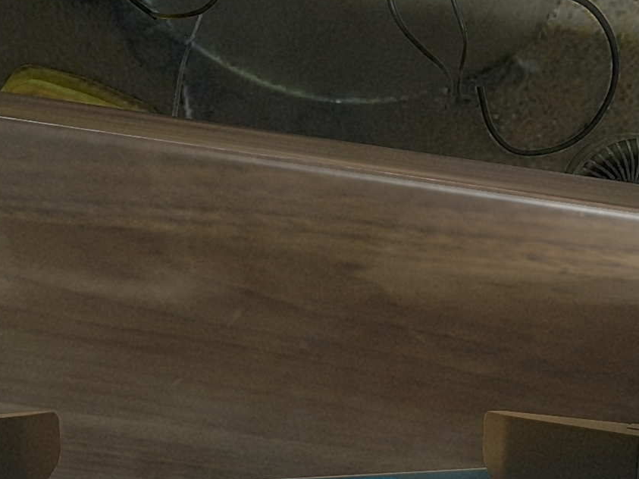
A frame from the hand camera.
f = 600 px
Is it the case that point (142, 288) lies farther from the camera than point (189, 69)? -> Nope
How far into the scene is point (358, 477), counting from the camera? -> 13.8 cm
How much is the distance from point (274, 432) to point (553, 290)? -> 11.1 cm
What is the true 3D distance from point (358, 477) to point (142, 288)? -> 9.5 cm
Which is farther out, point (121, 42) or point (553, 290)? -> Point (121, 42)
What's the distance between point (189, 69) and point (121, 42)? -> 11.7 cm
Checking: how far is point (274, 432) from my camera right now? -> 22.1 cm
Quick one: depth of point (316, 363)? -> 20.6 cm
